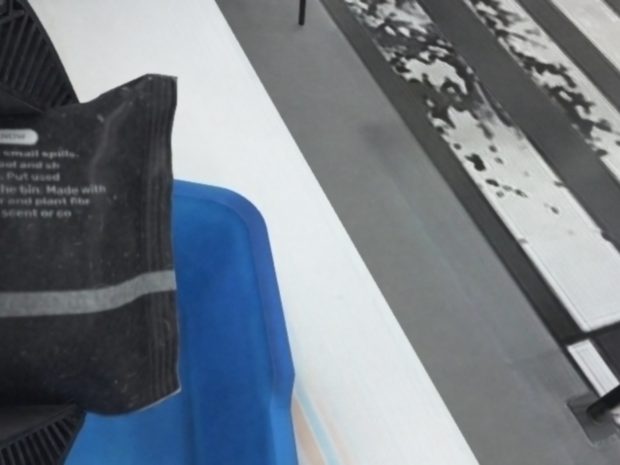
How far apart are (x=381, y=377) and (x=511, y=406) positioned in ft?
3.782

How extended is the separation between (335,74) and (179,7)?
1513 mm

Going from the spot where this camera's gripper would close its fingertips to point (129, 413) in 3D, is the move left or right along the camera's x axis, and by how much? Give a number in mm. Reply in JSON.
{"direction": "right", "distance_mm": 22}

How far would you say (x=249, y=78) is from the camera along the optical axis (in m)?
0.571

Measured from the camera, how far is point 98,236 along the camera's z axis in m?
0.157

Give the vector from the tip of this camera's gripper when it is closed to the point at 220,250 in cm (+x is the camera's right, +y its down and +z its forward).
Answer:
(2.2, 0.0, 17.1)

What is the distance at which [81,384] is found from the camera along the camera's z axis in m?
0.165

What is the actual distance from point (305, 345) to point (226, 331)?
83mm

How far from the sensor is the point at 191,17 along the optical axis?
23.58 inches

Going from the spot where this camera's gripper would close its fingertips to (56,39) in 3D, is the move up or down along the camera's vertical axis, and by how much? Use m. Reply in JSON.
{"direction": "up", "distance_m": 0.160}

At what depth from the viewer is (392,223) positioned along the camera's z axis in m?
1.703

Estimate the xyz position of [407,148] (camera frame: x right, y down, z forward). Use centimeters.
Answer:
(29.6, -25.5, 195.3)

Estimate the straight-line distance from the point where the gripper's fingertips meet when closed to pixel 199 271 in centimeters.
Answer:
18.2

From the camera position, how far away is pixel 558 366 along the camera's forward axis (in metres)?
1.587

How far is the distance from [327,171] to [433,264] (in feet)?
1.233

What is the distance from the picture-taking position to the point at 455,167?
198.8 centimetres

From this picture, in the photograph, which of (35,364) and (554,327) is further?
(554,327)

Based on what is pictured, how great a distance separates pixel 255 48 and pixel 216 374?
5.834 feet

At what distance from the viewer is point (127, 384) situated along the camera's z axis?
174 millimetres

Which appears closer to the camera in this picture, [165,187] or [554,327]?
[165,187]

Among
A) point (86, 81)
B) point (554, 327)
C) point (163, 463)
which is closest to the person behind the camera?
point (163, 463)

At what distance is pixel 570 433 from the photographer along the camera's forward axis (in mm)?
1459

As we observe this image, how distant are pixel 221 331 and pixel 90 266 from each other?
19.0cm

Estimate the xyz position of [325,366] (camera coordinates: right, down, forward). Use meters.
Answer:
(0.010, 0.084, 0.404)

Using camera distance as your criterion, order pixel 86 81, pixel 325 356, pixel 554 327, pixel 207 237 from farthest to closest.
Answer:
pixel 554 327
pixel 86 81
pixel 325 356
pixel 207 237

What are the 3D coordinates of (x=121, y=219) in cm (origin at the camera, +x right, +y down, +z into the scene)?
(-4.7, -0.3, 16.5)
